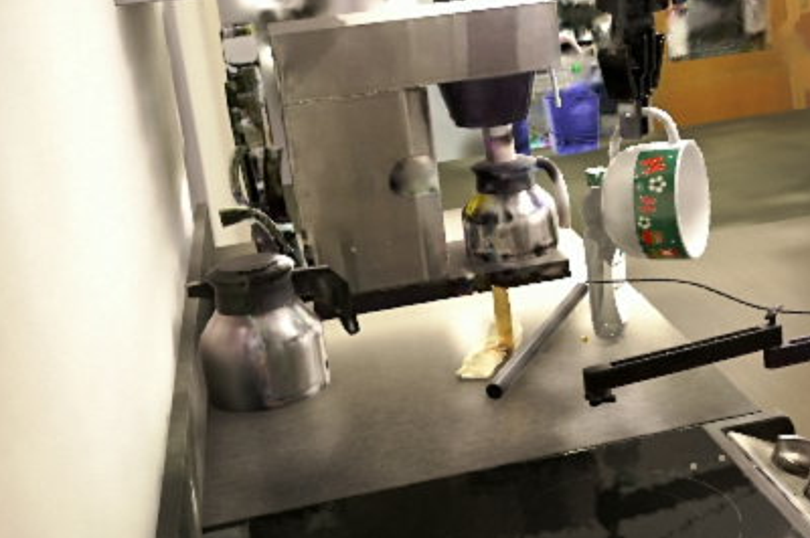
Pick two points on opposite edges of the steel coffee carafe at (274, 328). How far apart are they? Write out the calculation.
Physical size ≈ 20.6 cm
Edges: (198, 345), (354, 311)
Size in pixels = √((354 − 198)² + (345 − 311)²) = 160 px
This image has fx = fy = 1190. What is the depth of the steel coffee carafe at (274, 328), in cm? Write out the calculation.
Distance from the camera = focal length × physical size ÷ size in pixels = 1190 × 20.6 ÷ 160 = 153.2 cm
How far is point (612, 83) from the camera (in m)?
1.146
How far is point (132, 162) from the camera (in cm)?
139.4
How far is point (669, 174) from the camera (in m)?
1.153
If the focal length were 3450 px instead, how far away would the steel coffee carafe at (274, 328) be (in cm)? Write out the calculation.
Distance from the camera = focal length × physical size ÷ size in pixels = 3450 × 20.6 ÷ 160 = 444.2 cm
